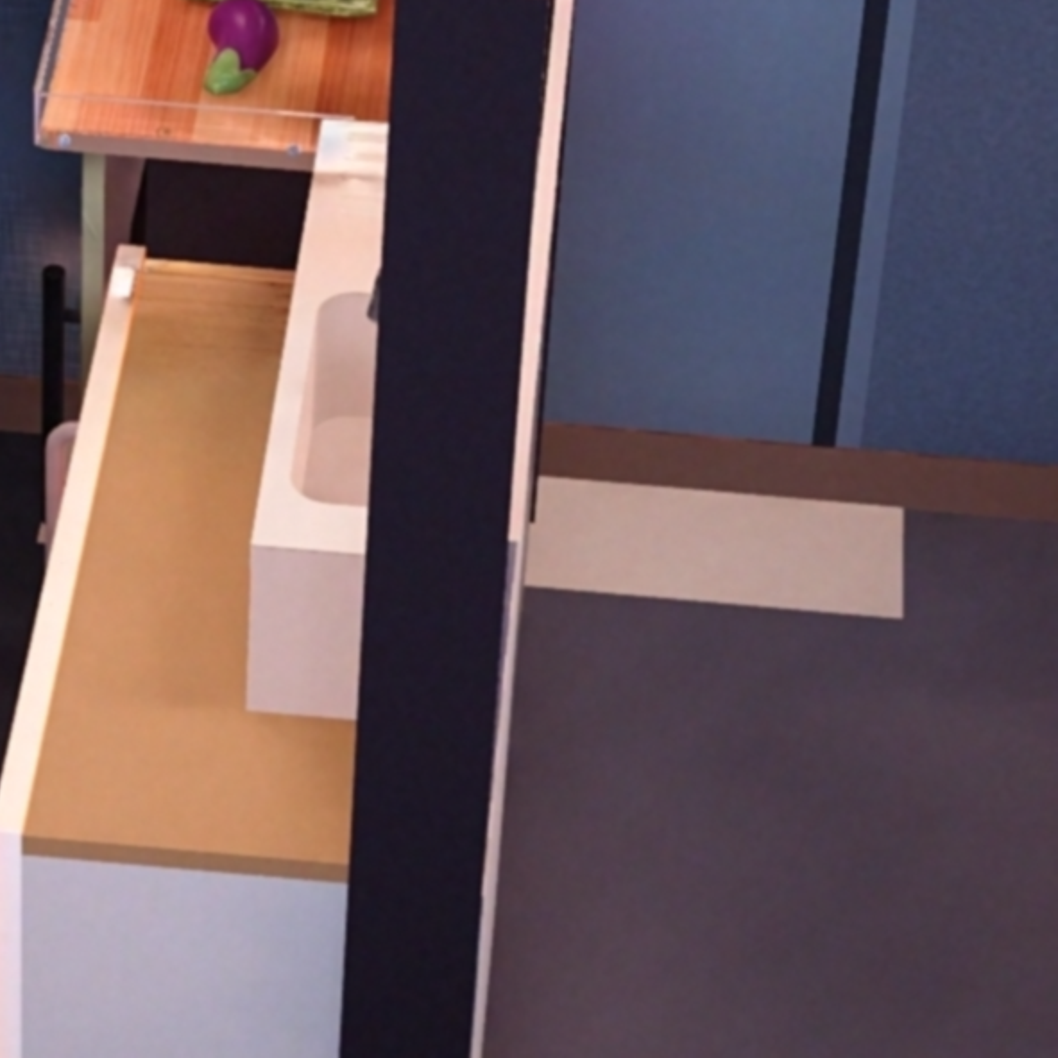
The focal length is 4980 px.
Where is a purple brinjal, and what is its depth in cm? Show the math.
Pixel: (247, 25)
Endpoints: (213, 43), (277, 48)
Size in the image = sqrt((277 - 213)^2 + (48 - 43)^2) = 64 px
Actual size: about 3.4 cm
Distance = focal length * actual size / size in the image = 4980 * 3.4 / 64 = 264.6 cm
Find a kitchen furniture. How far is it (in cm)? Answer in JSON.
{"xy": [24, 758], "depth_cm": 228.0}
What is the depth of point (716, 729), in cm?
300.0
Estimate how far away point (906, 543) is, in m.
3.15
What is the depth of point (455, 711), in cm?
215.9
